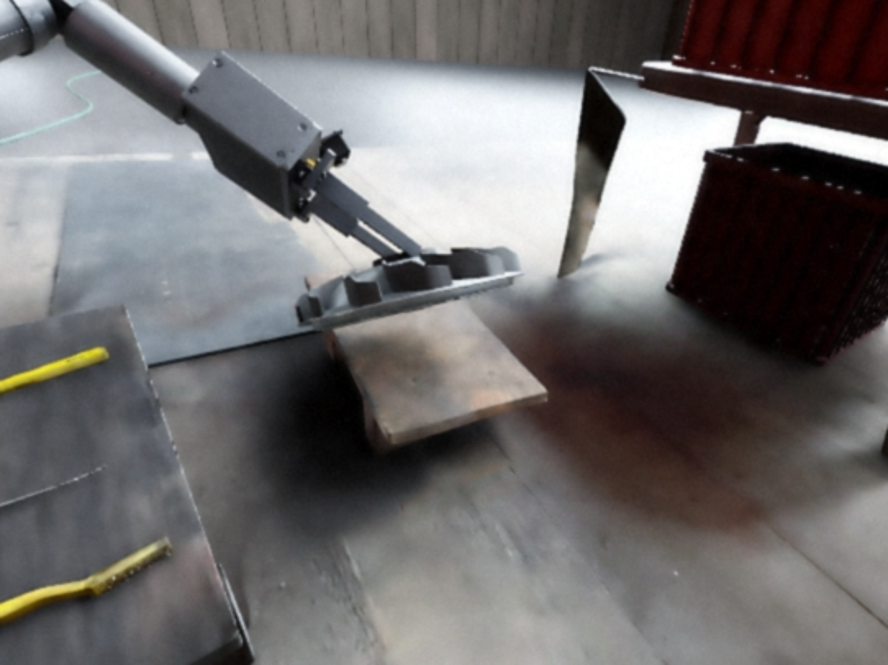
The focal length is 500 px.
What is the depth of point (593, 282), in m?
0.94
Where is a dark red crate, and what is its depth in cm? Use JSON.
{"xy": [833, 257], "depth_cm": 70.5}
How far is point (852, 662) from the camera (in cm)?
39.8
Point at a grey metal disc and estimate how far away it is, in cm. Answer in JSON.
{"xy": [412, 287], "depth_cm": 38.3}
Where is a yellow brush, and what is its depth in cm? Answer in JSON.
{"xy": [38, 374], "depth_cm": 44.3}
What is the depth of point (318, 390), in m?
0.61
